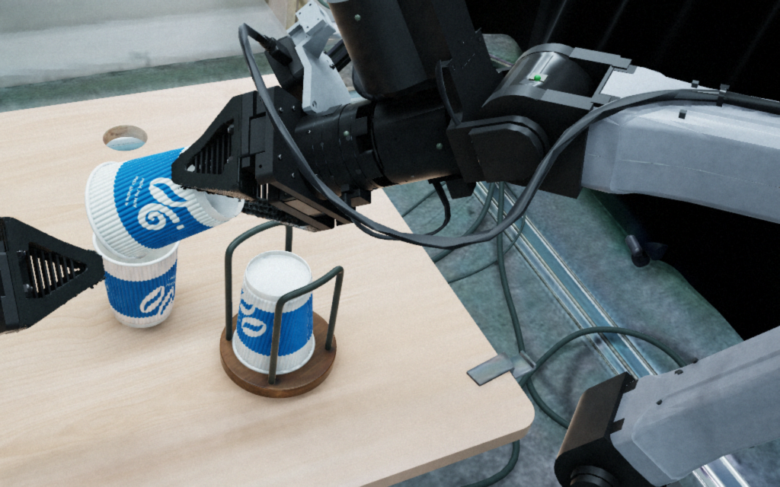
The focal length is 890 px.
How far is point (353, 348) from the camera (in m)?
0.845
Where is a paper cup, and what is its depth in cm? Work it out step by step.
Location: (117, 193)
Endpoints: (143, 156), (179, 240)
Size in pixels = sqrt((179 - 143)**2 + (240 - 156)**2) = 91 px
Physical size ~ 6.4 cm
Depth = focal length * physical size / size in pixels = 890 * 6.4 / 91 = 62.6 cm
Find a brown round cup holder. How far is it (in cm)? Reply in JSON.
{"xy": [266, 384], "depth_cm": 78.4}
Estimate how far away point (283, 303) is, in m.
0.712
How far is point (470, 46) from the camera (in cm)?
51.5
